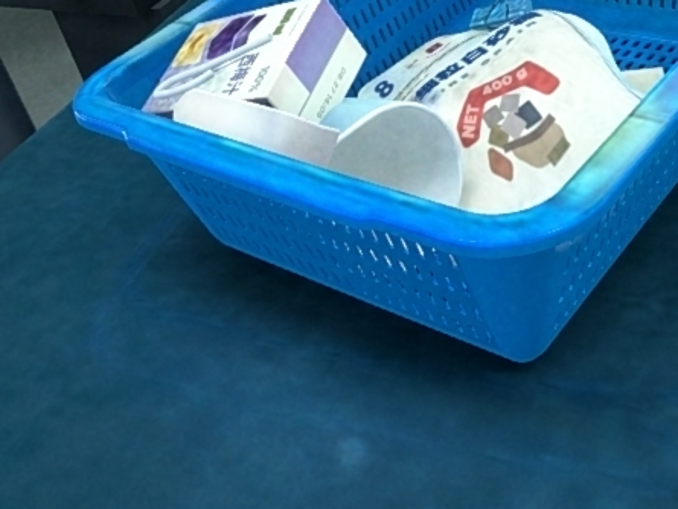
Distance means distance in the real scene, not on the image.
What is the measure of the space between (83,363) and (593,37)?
304 mm

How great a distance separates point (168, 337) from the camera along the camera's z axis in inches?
17.72

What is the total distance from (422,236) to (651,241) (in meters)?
0.168

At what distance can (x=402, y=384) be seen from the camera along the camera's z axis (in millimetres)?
392

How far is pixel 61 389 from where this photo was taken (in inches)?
17.29

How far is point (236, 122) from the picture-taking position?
38.8cm

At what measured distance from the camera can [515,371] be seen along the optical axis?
0.383 m

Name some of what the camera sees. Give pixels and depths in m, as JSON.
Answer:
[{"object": "blue basket", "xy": [556, 258], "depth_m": 0.330}]

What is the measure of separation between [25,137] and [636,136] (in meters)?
0.652

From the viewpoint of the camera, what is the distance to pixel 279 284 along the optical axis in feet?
1.515

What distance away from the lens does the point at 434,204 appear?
1.013ft

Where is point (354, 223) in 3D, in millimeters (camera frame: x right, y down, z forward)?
(5, -11, 317)

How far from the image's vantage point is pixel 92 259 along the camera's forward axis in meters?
0.515

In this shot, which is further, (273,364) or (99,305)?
(99,305)

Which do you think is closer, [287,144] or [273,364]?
[287,144]

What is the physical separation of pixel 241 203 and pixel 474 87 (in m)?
0.136

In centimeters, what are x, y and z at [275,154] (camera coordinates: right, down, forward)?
(-2.4, -3.8, 35.5)

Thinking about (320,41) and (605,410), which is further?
(320,41)
